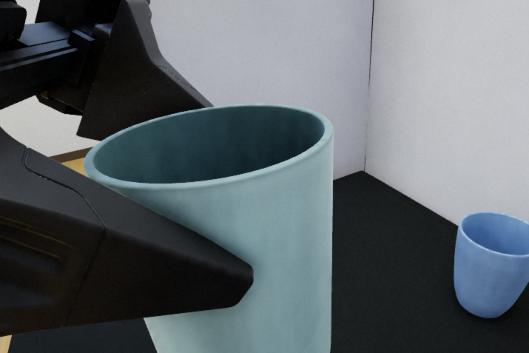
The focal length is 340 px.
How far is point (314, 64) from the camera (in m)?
0.587
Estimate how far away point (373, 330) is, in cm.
38.7
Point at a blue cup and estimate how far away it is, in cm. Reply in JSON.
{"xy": [483, 256], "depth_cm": 34.1}
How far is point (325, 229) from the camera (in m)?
0.096
